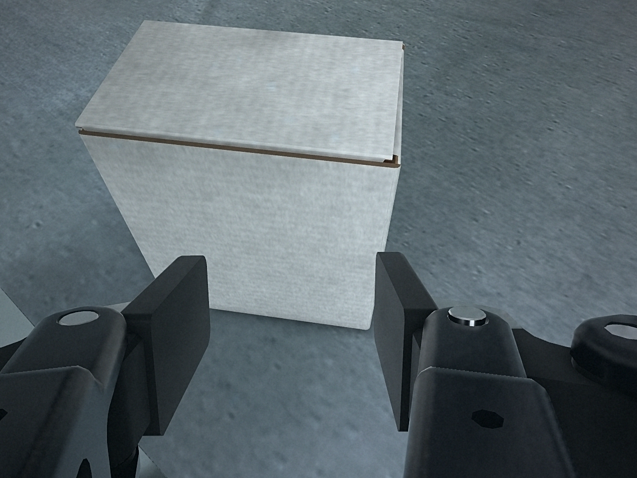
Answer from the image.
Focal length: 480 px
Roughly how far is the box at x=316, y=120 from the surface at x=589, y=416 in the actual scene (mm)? 163
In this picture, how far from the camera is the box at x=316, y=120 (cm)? 20.1
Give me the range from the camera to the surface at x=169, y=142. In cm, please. 19.7
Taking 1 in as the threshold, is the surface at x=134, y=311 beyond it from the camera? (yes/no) Yes.
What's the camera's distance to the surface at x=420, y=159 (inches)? 15.6
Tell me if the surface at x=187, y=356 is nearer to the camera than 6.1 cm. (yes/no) No.
